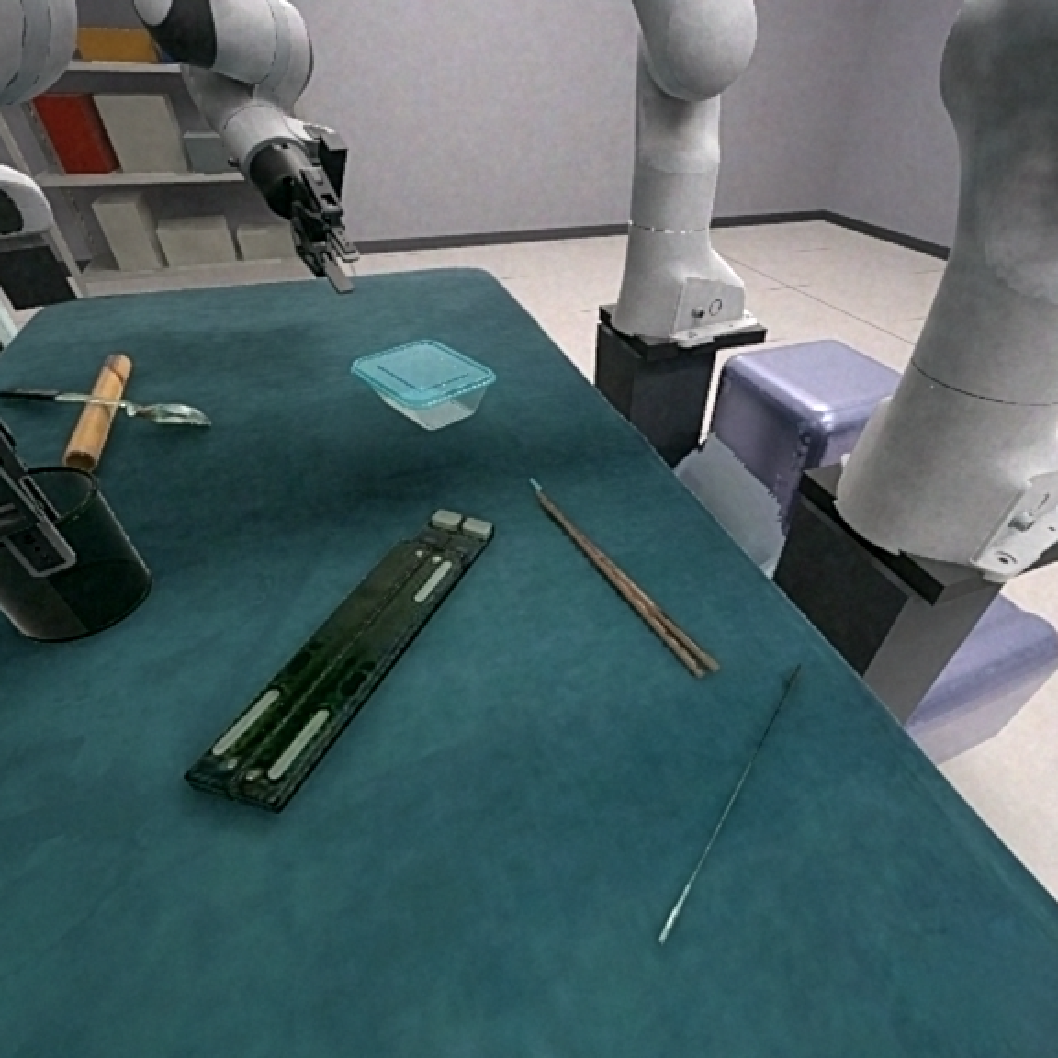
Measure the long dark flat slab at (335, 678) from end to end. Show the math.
True size: about 26.1 cm
Edge pixels: (227, 798), (481, 520)
Apparent size = sqrt((481 - 227)^2 + (798 - 520)^2) = 377 px
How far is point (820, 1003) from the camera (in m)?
0.266
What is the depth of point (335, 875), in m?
0.300
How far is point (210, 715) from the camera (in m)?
0.368
